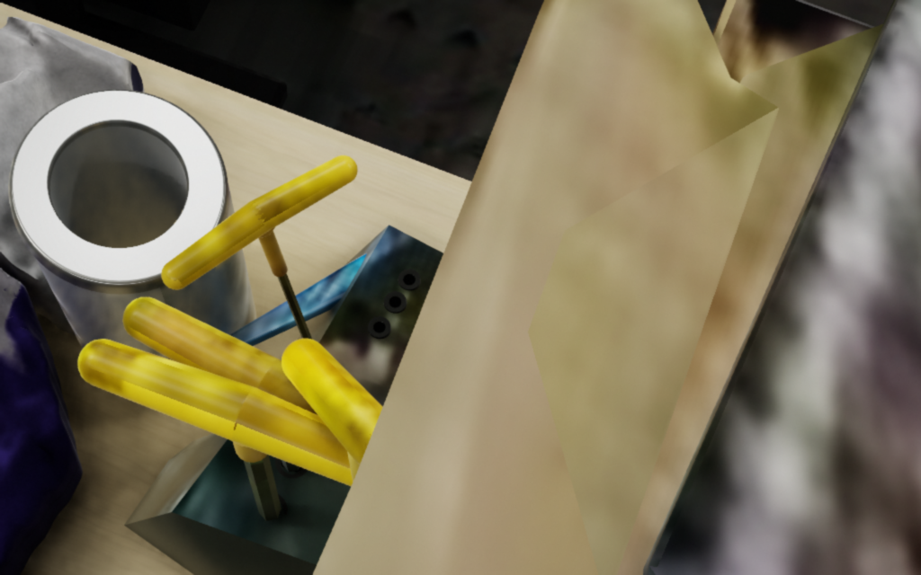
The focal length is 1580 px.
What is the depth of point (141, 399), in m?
0.571
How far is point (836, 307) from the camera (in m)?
0.449
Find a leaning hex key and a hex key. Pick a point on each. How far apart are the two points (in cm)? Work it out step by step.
Leaning hex key: pixel (322, 375), depth ≈ 56.3 cm
Hex key: pixel (104, 362), depth ≈ 57.2 cm
Difference in the image plane ≈ 8.0 cm
Depth difference = 57.2 − 56.3 = 0.9 cm
Total distance = √(difference in the image plane² + depth difference²) = √(8.0² + 0.9²) = 8.1 cm
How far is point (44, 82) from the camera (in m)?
0.762
